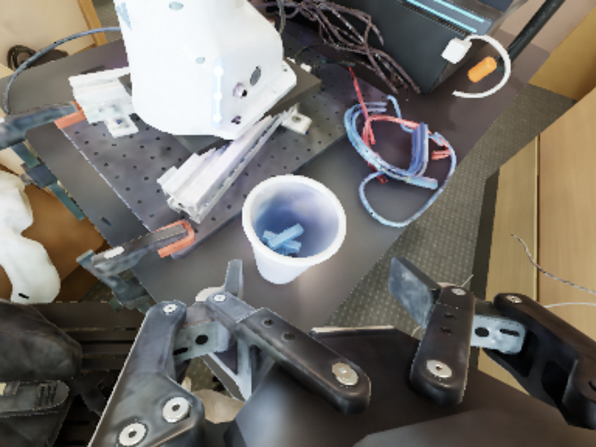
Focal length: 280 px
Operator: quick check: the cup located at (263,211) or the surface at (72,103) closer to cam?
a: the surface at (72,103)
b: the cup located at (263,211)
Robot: b
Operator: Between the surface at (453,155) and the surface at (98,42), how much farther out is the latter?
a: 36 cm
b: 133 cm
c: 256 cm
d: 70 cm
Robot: d
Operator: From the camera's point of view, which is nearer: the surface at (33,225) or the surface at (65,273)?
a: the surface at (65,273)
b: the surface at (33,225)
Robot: b
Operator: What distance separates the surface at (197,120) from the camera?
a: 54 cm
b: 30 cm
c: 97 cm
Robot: b
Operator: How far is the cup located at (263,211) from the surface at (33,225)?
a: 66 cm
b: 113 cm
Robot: a
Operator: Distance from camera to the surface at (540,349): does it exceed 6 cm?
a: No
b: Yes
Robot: b
